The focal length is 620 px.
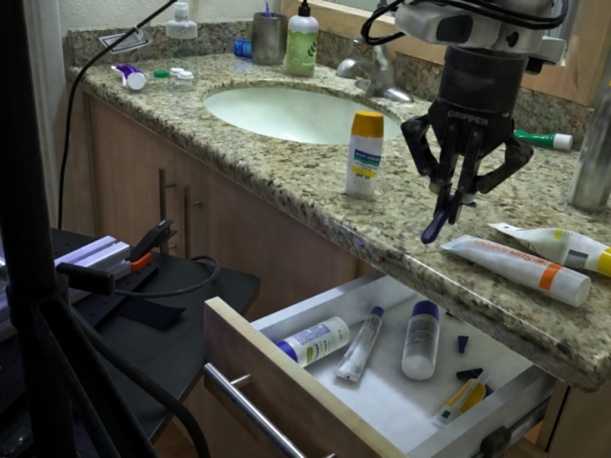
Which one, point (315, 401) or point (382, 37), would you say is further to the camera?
point (382, 37)

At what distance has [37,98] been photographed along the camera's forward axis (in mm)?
1359

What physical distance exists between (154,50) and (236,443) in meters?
0.88

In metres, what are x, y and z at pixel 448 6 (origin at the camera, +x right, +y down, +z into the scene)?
(0.121, -0.188, 0.527)

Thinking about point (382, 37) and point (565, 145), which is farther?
point (565, 145)

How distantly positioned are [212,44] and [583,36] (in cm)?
85.3

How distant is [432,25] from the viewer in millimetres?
514

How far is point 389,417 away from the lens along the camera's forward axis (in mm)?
659

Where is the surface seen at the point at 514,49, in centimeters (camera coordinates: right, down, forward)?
(17.9, -15.4, 53.4)

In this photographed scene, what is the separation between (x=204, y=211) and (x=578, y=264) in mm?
619

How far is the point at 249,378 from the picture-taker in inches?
24.78

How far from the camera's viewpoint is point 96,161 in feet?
4.64

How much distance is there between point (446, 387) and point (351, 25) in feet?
3.14

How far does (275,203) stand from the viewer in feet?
2.84

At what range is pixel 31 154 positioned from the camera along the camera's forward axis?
1.262 ft

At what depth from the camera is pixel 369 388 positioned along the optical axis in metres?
0.70

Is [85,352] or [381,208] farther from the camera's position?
[381,208]
